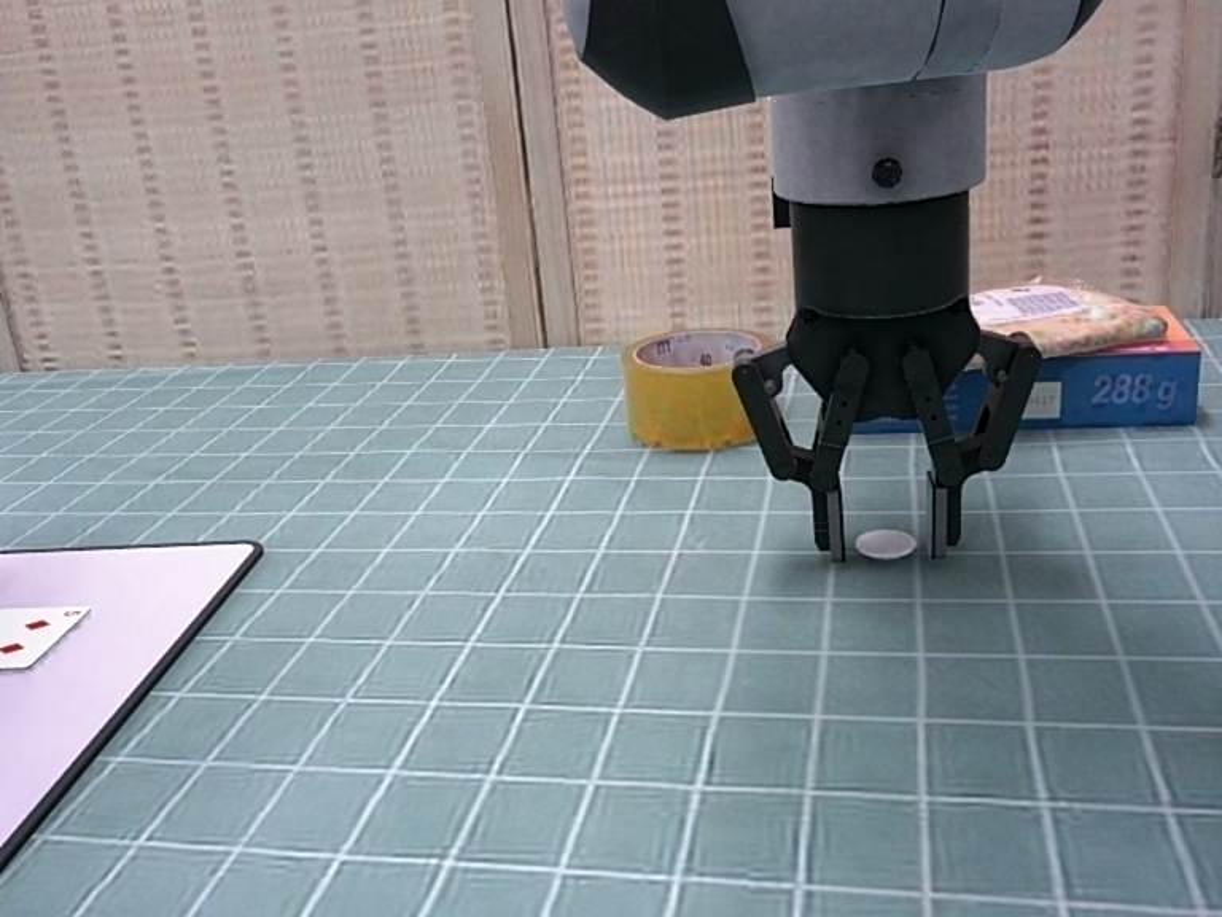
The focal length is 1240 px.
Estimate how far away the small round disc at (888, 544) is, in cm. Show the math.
True span ≈ 2.8 cm
Edges: (854, 544), (916, 544)
Apparent span = 916 - 854 = 62 px
Distance from the camera = focal length · true span / apparent span = 1240 · 2.8 / 62 = 56.0 cm
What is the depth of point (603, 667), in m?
0.520
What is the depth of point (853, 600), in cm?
55.3
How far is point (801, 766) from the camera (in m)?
0.444
